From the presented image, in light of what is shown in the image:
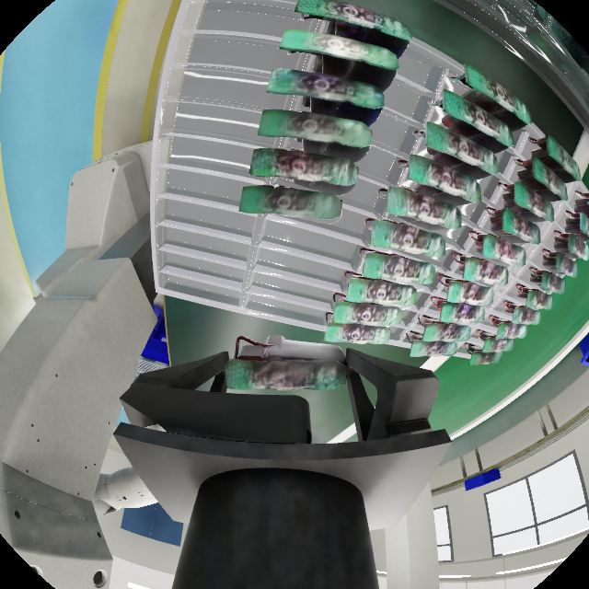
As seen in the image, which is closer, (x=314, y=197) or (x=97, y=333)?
(x=314, y=197)

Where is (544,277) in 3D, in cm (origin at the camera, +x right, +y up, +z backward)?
(29.5, 2.0, -20.8)

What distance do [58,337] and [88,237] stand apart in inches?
17.34

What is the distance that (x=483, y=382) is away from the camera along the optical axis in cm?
45.5

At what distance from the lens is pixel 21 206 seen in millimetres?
871

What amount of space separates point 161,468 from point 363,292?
20.6cm

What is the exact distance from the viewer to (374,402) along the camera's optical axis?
0.478 metres

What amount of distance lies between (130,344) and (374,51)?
0.514 meters

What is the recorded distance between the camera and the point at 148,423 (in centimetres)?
7.5

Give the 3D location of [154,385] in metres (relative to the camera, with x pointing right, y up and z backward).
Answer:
(-0.053, -0.034, -0.085)

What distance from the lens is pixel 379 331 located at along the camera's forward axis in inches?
10.81

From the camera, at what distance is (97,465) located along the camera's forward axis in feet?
0.842

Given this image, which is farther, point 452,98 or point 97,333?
point 97,333

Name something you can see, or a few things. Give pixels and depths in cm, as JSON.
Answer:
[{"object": "green circuit board", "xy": [387, 238], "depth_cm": 19.4}]

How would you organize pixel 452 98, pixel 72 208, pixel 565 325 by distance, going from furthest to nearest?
pixel 72 208 > pixel 565 325 > pixel 452 98

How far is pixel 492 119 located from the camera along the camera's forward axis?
0.410ft

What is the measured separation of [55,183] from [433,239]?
1534 mm

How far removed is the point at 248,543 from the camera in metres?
0.038
